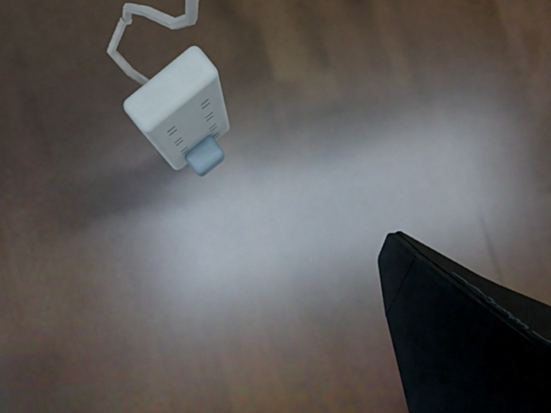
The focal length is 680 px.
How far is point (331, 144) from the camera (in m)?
0.798
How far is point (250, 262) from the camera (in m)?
0.784
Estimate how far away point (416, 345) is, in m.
0.131
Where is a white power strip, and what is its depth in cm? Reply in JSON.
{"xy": [174, 101], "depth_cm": 49.3}
